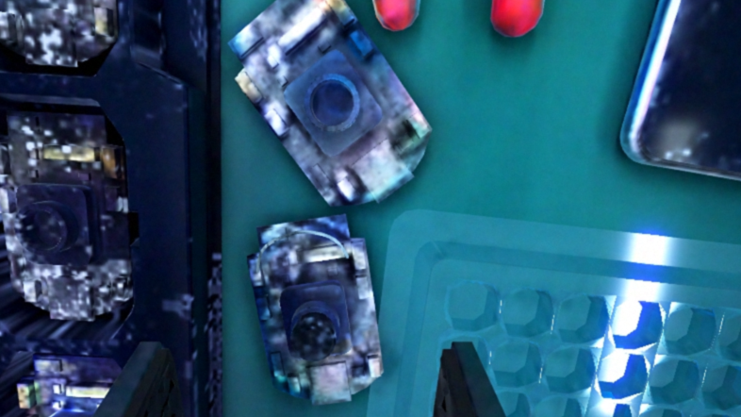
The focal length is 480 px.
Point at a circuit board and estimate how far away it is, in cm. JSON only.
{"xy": [43, 228], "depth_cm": 15.0}
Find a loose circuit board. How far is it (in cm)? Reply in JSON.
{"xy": [293, 260], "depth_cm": 16.3}
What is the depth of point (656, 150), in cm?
14.9
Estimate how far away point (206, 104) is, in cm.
15.2
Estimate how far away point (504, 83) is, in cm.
15.6
